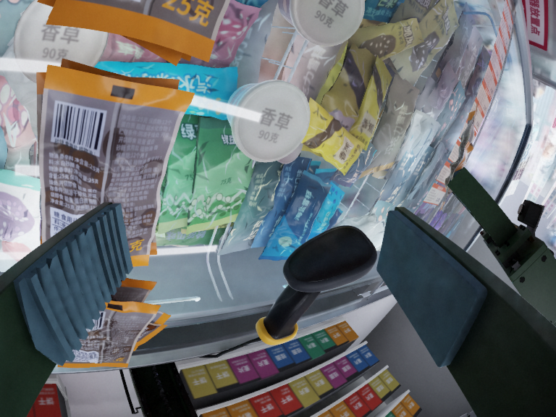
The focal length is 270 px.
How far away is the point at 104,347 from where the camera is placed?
0.570 ft

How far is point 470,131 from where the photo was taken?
0.208 m

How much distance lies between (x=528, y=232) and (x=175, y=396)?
843 mm

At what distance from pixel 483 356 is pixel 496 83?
542mm

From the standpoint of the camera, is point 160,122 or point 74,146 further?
point 160,122

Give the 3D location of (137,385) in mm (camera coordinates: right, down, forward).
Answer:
(-377, 477, 566)

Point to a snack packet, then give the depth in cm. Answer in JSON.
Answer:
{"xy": [467, 148], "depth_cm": 22.2}

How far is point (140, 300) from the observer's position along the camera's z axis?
0.664 ft

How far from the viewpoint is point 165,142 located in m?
0.127

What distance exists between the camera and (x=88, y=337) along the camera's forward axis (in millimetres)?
154

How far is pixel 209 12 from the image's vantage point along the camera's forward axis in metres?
0.095

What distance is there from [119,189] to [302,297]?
0.213 meters

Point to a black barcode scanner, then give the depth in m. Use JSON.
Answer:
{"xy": [341, 257], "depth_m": 0.253}

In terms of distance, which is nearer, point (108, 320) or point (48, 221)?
point (48, 221)

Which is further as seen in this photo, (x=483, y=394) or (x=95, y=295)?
(x=95, y=295)

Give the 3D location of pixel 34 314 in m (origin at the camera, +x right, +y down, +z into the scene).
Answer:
(-0.049, 0.021, 0.037)

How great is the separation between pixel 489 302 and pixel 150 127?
13.9cm

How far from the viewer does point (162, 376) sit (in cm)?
65.5

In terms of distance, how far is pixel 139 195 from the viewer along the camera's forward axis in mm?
131
